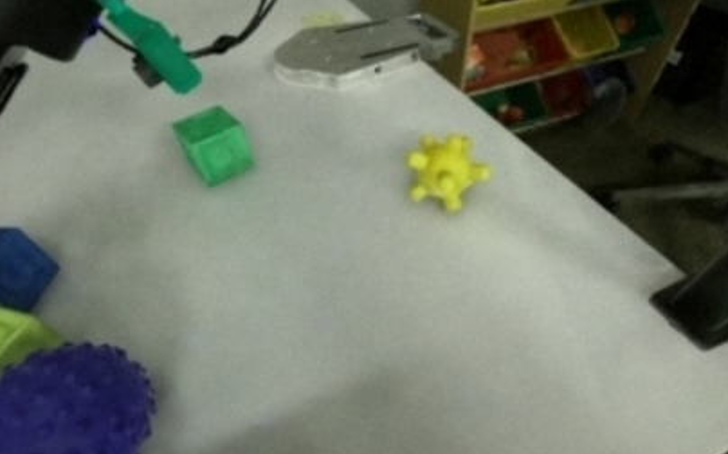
[request] quick q: the green block at column 204, row 134 under 0.8 meters from the cam?
[reply] yep
[request] How far does the yellow spiky toy at column 447, row 168 lie from the point of view of this shot in meters? Leave out the unit.
[reply] 0.331
[request] What distance is the purple ball at column 49, row 411 from the camera at in meters? Leave out the unit.
[reply] 0.174
[request] How far is the surface at column 242, row 13 from where the picture was taken in meters? Leave out the unit.
[reply] 0.770
[request] Is the surface at column 314, row 444 in excess of 0.1 meters from the lens?
[reply] yep
[request] Find the distance between the surface at column 145, row 200 and the camera. I need it in meters. Leave out the unit.
[reply] 0.392
[request] If you measured straight from the purple ball at column 49, row 411 to the green block at column 204, row 134 with a ruler, what would you get in meters? Leave out the unit.
[reply] 0.271
